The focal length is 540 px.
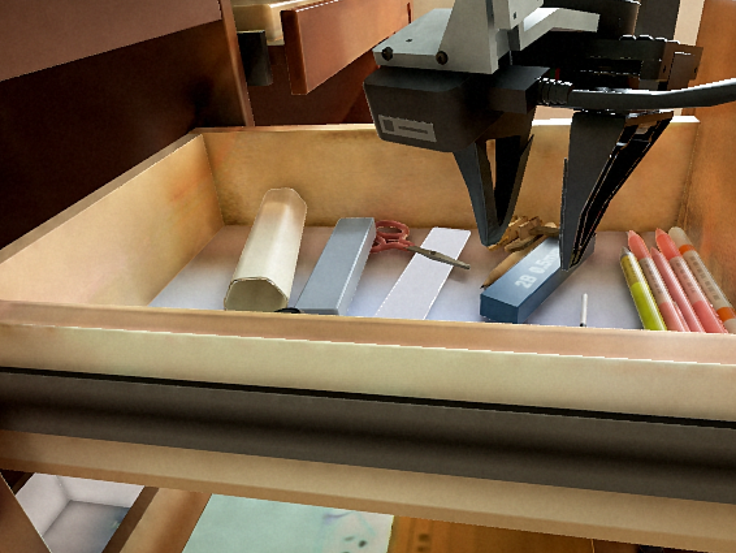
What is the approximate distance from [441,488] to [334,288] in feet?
0.454

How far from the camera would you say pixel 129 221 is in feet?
1.055

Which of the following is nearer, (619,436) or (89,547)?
(619,436)

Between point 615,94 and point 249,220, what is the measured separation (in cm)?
32.1

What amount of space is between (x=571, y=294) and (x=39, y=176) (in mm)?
448

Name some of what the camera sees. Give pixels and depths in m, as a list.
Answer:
- cream elongated block [255,283]: 0.341 m
- yellow green writing utensil [635,276]: 0.300 m
- grey-blue oblong case [350,242]: 0.347 m
- ruler [429,280]: 0.330 m
- pink pen [658,290]: 0.288 m
- reddish-brown wooden panel [312,44]: 0.420 m

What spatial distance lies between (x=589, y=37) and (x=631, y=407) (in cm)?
14.3

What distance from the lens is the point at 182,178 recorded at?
1.230 feet

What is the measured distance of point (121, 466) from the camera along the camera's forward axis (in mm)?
228

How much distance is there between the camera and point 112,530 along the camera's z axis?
66.3cm

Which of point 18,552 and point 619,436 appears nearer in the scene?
point 619,436

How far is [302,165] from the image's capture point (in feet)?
1.296

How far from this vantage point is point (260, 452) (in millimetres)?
199

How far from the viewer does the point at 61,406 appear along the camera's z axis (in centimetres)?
20.8

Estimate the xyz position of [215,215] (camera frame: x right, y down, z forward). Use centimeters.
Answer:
(-11.8, -4.7, 42.0)

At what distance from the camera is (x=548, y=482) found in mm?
177

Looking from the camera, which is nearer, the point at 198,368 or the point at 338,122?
the point at 198,368

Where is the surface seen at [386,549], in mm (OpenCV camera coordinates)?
(12, 166, 329)
